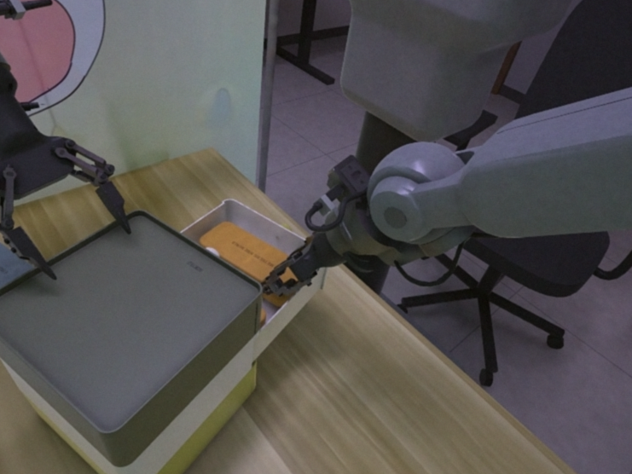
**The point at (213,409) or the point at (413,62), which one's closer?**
The point at (213,409).

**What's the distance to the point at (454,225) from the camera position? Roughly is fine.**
About 15 in.

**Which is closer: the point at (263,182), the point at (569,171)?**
The point at (569,171).

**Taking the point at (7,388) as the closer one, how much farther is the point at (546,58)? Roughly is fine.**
About 33 in.

